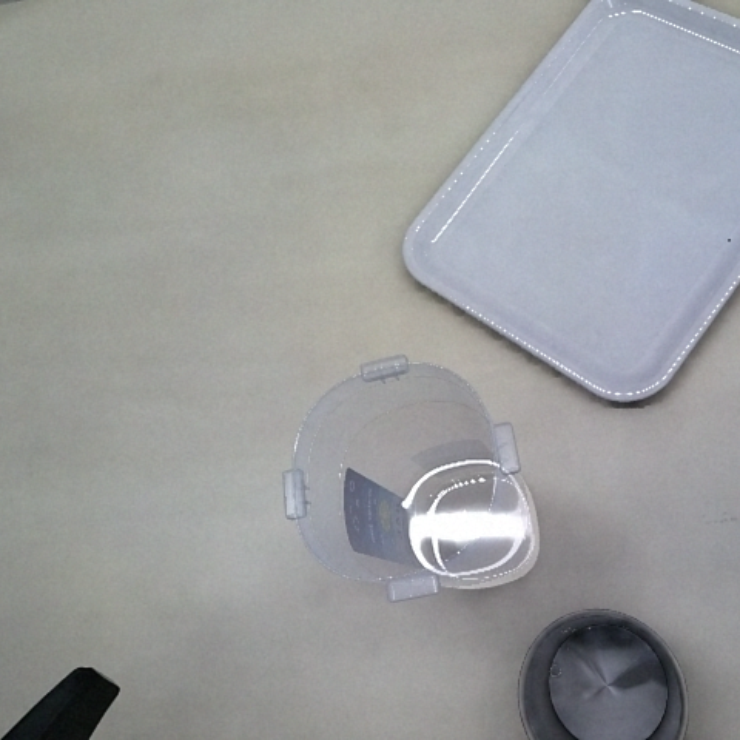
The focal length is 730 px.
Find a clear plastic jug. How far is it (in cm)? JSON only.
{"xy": [407, 430], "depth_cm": 34.2}
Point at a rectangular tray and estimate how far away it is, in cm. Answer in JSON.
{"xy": [589, 201], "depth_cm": 46.9}
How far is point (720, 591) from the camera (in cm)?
37.9
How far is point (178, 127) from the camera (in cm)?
57.4
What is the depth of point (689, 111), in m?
0.474
